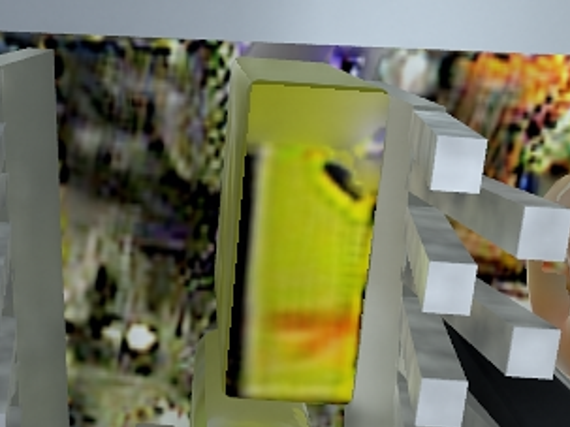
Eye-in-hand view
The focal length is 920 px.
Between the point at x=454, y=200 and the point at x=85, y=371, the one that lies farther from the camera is the point at x=85, y=371.
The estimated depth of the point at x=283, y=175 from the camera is 3 in.
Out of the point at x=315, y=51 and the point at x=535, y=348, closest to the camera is the point at x=535, y=348.
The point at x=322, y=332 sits 4 in from the camera.
